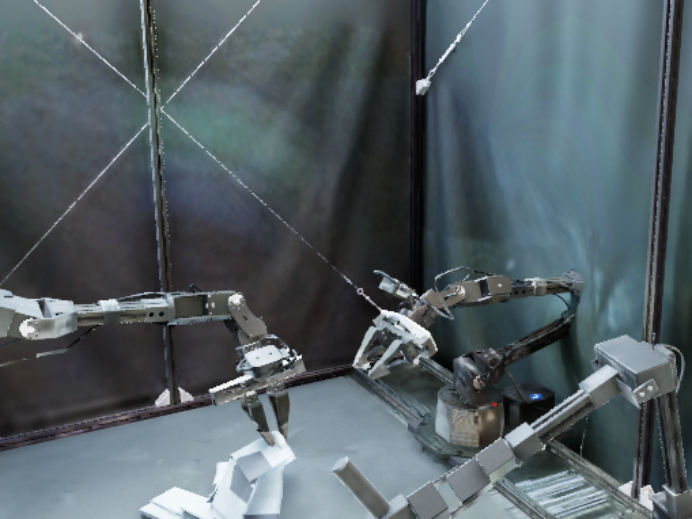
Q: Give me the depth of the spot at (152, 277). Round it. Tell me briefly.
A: 164 centimeters.
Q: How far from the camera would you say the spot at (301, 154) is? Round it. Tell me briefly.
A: Around 172 centimeters.
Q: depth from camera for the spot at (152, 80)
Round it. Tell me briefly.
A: Estimated at 152 centimeters.
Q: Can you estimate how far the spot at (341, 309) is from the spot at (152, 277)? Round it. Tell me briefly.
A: roughly 45 centimeters
